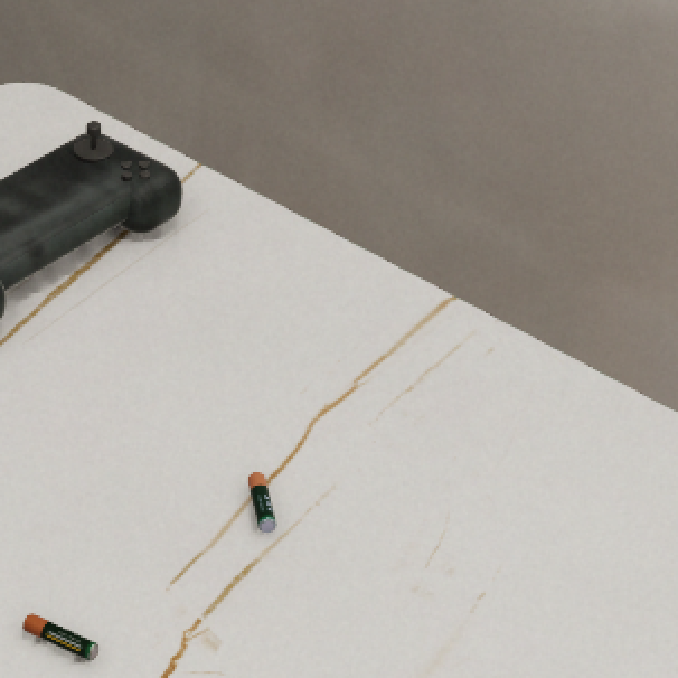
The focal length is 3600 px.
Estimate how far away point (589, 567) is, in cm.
199.4
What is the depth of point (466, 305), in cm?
220.3
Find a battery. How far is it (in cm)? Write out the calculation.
Location: (77, 645)
Endpoints: (24, 620), (98, 654)
Size in pixels = √((98 − 24)² + (654 − 620)²) = 81 px
Actual size ≈ 4.5 cm
Depth = focal length × actual size / size in pixels = 3600 × 4.5 / 81 = 200.0 cm
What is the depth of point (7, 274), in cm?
216.7
